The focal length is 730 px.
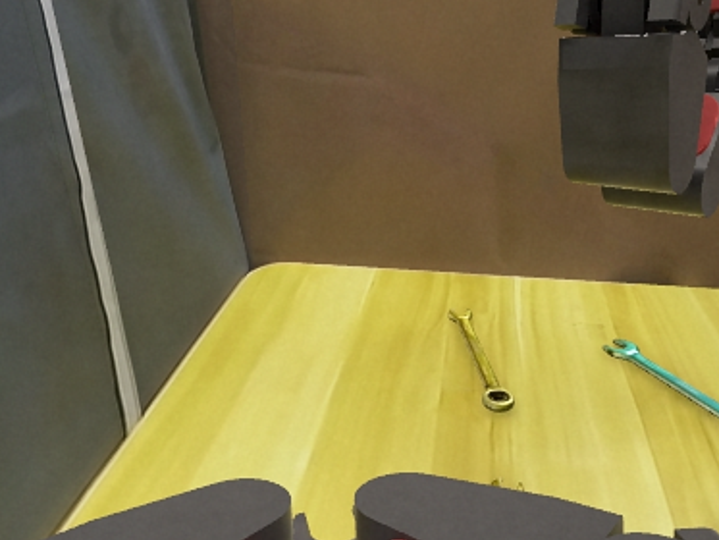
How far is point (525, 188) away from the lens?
29.35 inches

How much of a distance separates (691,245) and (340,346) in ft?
1.222

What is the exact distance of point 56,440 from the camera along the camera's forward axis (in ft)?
1.466

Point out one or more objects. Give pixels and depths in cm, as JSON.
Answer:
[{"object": "gold ratcheting wrench", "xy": [488, 378], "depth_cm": 57.6}]

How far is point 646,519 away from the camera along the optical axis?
447 mm

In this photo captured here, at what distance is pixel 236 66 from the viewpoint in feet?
2.425

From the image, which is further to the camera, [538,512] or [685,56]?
[685,56]

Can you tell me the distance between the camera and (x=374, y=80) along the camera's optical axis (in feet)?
2.381

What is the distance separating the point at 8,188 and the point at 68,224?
0.208 ft

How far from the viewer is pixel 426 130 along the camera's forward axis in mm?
738

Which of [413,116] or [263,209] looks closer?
[413,116]

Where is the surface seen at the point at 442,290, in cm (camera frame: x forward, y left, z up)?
(73.9, -8.3, -2.0)

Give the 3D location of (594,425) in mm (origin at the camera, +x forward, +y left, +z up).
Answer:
(532, -166, -110)

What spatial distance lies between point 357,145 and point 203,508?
0.619 metres

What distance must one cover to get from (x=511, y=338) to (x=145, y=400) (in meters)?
0.314

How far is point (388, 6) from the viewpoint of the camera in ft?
2.280

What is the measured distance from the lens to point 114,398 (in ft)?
1.701

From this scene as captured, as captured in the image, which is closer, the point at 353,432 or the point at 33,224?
the point at 33,224
